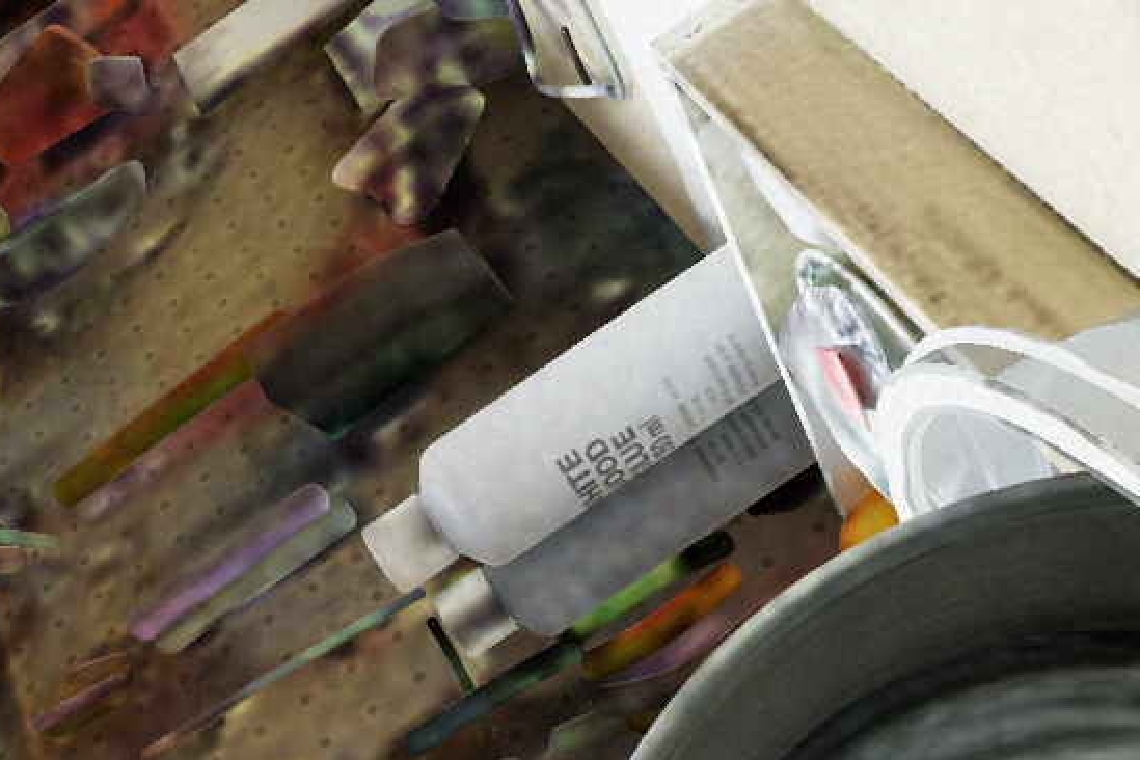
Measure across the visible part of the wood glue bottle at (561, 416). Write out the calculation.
Actual span: about 5.0 cm
Edge pixels: (532, 373), (612, 491)
Span in the image = sqrt((612 - 532)^2 + (491 - 373)^2) = 143 px
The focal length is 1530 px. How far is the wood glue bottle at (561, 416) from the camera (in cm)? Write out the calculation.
Distance from the camera = focal length * actual span / span in the image = 1530 * 5.0 / 143 = 53.5 cm
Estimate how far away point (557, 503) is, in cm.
53.3
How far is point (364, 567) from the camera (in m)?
0.717
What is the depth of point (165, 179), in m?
0.923
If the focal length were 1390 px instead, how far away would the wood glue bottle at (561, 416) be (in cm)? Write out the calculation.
Distance from the camera = focal length * actual span / span in the image = 1390 * 5.0 / 143 = 48.6 cm
